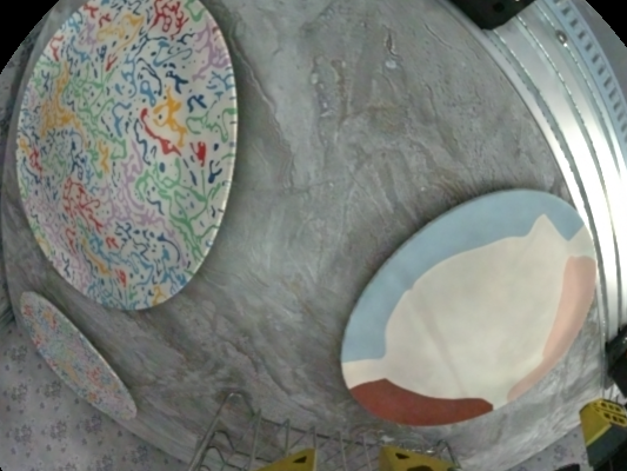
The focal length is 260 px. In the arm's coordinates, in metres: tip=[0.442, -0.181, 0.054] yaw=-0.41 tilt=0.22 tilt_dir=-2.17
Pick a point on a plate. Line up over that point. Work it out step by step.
Plate: at (458, 310)
Going straight down, the gripper lands at: (345, 340)
Offset right in the image ~ 0.080 m
Offset up in the image ~ 0.023 m
Image right, in the arm's axes = (cos(yaw), sin(yaw)) = (cos(-0.41), sin(-0.41)) = (0.917, -0.399)
Image up, in the arm's axes = (-sin(yaw), cos(yaw)) = (0.399, 0.917)
Move = offset right * image right + offset up * image up = 0.080 * (0.917, -0.399) + 0.023 * (0.399, 0.917) = (0.083, -0.011) m
Goal = tip + move = (0.442, -0.181) + (0.083, -0.011) = (0.525, -0.192) m
Length of the move = sqrt(0.083**2 + (-0.011)**2) = 0.084 m
Lined up already (within 0.02 m)? 0.084 >= 0.02, so no
